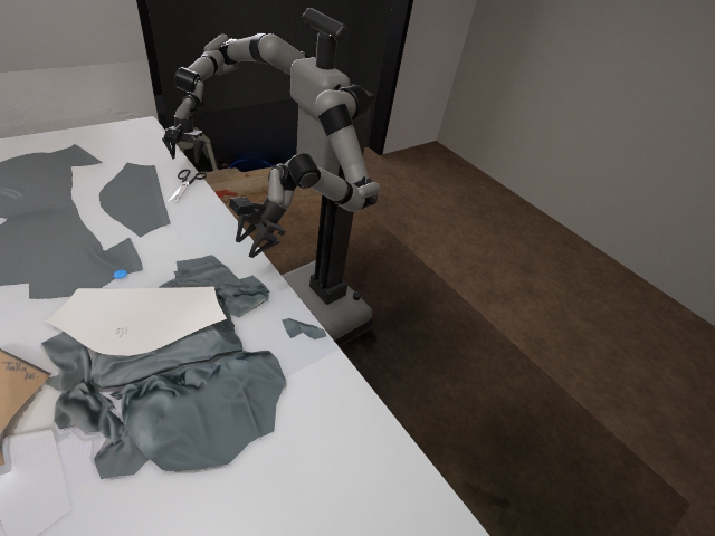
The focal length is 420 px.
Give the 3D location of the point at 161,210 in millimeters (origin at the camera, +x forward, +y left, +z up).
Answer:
(1375, 639, 188)

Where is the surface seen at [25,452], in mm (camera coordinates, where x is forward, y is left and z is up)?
(811, 639, -355)

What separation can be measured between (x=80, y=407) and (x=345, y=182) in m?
0.782

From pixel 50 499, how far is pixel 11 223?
2.828ft

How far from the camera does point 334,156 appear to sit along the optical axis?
148.3 cm

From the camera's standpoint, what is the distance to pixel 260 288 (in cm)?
118.8

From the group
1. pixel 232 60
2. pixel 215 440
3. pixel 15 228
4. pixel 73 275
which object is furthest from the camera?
pixel 232 60

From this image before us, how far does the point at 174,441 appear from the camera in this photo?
2.755 feet

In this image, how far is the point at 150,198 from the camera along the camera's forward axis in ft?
4.640

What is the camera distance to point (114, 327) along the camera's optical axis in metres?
0.994

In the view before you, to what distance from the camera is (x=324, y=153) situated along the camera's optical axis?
1.448m

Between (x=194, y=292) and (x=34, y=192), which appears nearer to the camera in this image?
(x=194, y=292)

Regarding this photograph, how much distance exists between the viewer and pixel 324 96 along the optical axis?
1.172m

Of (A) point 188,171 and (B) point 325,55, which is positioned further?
(A) point 188,171

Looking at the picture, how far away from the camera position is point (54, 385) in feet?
3.001

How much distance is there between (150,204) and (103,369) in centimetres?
64.2

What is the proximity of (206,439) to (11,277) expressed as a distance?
722 mm
